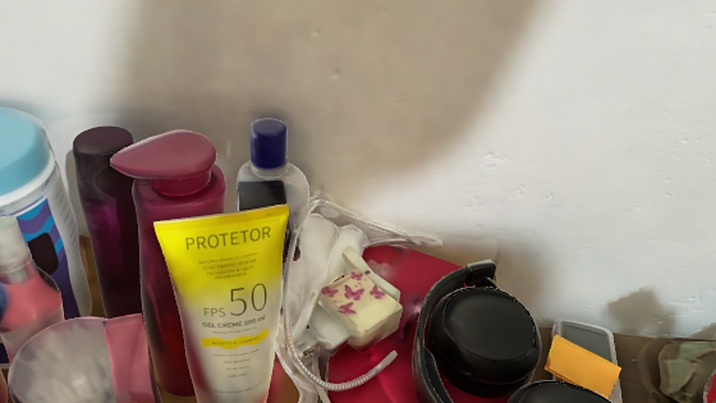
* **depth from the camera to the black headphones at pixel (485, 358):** 37.7 centimeters
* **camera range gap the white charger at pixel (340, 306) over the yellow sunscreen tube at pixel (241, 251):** 5.9 centimeters
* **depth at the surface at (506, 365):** 37.6 centimeters
